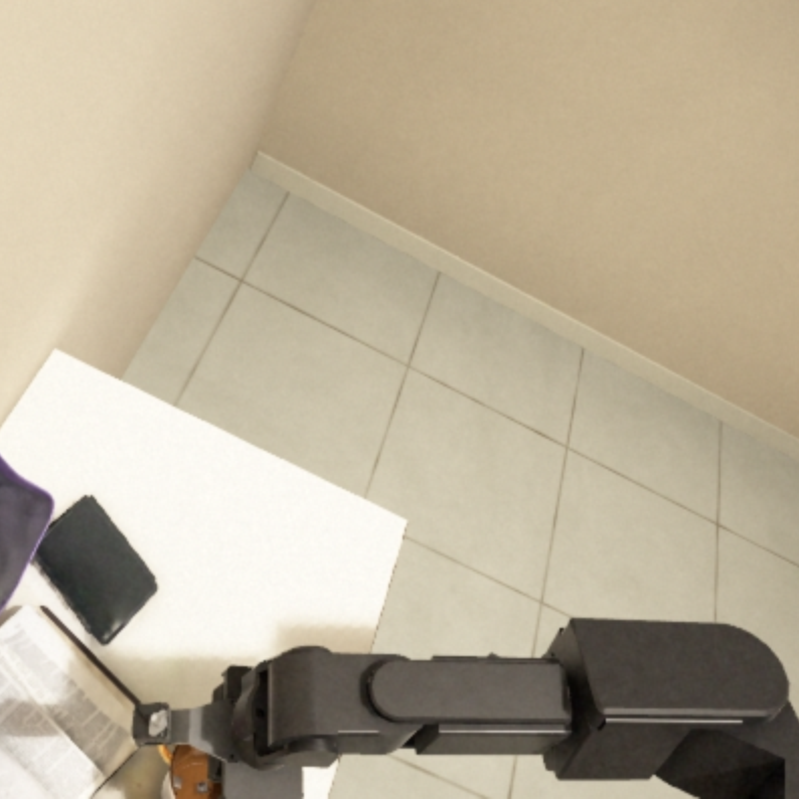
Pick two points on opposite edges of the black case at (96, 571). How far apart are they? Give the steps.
Physical size ≈ 13.0 cm
Endpoints: (56, 519), (132, 618)
Apparent size = √((132 - 56)² + (618 - 519)²) = 125 px
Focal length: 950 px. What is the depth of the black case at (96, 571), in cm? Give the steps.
Distance from the camera = focal length × physical size / apparent size = 950 × 13.0 / 125 = 98.8 cm
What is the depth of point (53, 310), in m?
0.994
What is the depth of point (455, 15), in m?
2.039
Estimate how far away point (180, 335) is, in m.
2.113
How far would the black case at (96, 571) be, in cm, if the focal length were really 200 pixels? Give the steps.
Distance from the camera = focal length × physical size / apparent size = 200 × 13.0 / 125 = 20.8 cm
